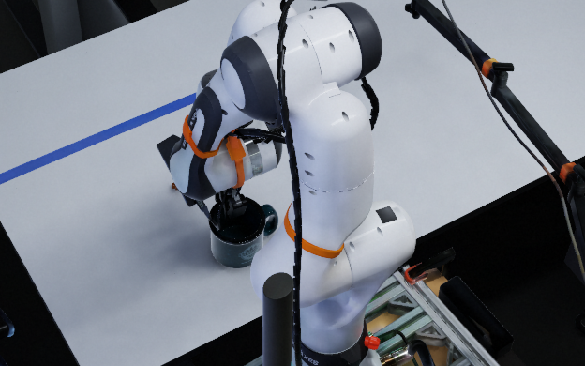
how far the point at (100, 73) from the point at (487, 141)
Report lengths in centimetres.
80

Find the distance between the point at (224, 221) and the camera. Report lengths in centimetres.
231

I'm trying to figure out if the point at (52, 269) or the point at (336, 66) is closer to the camera. Which?
point at (336, 66)

How far from the camera would you say the point at (562, 39) is (centimetres)?
266

What distance separates the point at (237, 209) from the camera (centimetres)?
217

Estimate how far from the lens the point at (487, 141) is. Report lengths in centimetres.
249

